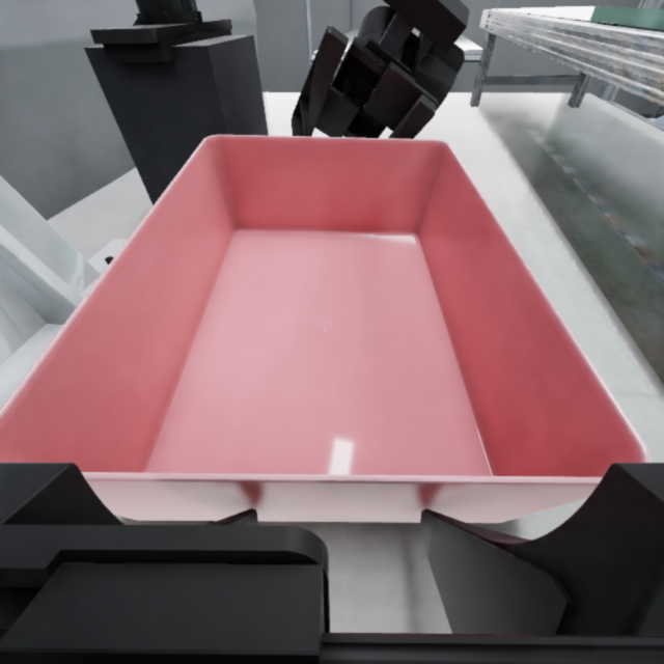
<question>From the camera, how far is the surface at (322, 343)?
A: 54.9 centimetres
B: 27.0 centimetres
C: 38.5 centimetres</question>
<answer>B: 27.0 centimetres</answer>
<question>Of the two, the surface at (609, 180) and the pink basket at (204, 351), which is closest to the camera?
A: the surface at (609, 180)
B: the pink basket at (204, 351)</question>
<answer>B: the pink basket at (204, 351)</answer>
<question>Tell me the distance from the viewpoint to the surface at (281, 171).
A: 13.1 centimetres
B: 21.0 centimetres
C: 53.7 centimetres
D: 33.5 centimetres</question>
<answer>D: 33.5 centimetres</answer>
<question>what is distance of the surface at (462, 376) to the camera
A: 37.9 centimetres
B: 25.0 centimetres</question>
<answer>B: 25.0 centimetres</answer>
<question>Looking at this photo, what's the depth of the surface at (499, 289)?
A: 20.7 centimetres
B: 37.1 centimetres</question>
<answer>A: 20.7 centimetres</answer>
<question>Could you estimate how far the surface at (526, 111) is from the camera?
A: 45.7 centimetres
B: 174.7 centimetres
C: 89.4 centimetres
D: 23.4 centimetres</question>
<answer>C: 89.4 centimetres</answer>
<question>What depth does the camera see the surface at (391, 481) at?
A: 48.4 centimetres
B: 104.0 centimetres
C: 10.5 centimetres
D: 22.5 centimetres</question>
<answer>C: 10.5 centimetres</answer>
